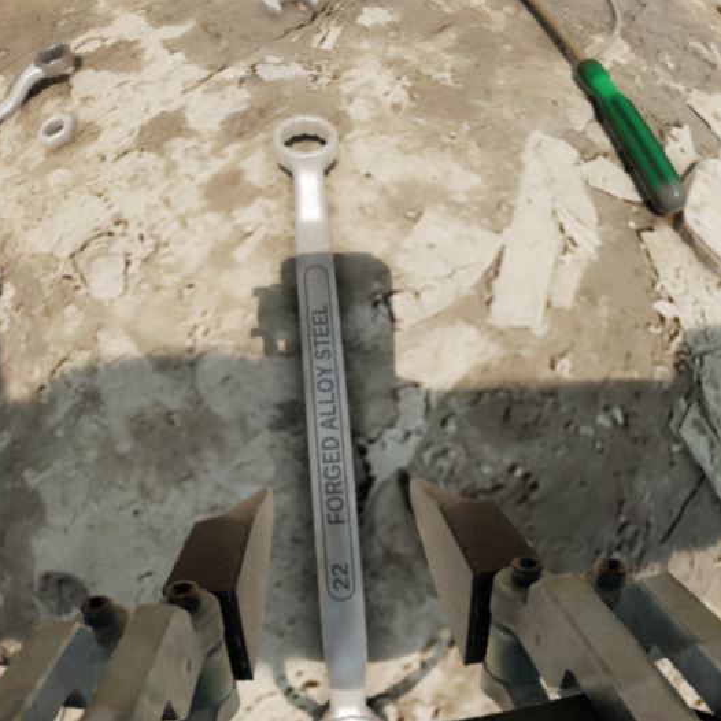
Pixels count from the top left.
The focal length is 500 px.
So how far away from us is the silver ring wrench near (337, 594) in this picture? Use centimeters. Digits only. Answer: 15.9
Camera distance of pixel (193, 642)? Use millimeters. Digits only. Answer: 56
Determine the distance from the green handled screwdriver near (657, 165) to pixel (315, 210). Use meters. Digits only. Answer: 0.182
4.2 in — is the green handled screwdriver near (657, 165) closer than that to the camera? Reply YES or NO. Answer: NO
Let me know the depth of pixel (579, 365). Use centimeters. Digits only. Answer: 20.8
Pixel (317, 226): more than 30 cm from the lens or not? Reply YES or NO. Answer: NO
